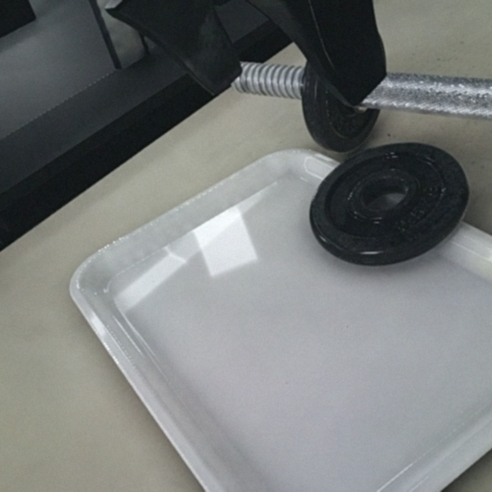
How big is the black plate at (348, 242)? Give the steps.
True size ≈ 9.2 cm
Opposite edges: (309, 221), (469, 187)
Size in the image = √((469 - 309)² + (221 - 187)²) = 164 px
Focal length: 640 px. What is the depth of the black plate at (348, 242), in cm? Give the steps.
Depth = focal length × true size / size in the image = 640 × 9.2 / 164 = 35.9 cm
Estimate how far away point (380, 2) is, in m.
0.684
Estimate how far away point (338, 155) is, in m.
0.472
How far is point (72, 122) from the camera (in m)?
0.568
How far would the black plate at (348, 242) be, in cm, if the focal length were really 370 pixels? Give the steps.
Depth = focal length × true size / size in the image = 370 × 9.2 / 164 = 20.8 cm
